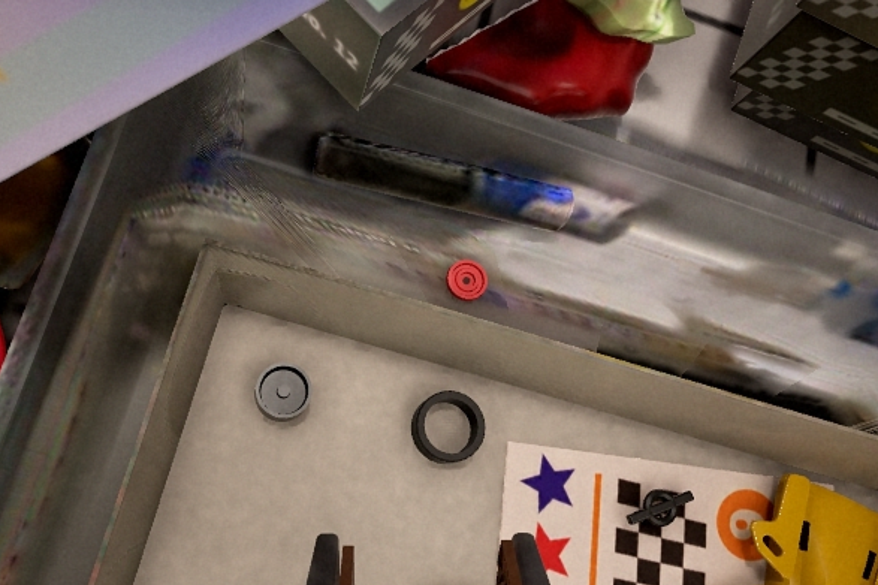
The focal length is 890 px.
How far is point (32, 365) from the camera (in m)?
0.228
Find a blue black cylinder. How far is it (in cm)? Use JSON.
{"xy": [551, 199], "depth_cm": 27.4}
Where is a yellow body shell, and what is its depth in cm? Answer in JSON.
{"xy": [827, 573], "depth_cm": 26.2}
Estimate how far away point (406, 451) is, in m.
0.264
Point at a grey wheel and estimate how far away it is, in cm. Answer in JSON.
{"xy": [277, 403], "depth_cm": 25.6}
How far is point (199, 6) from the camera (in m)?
0.168
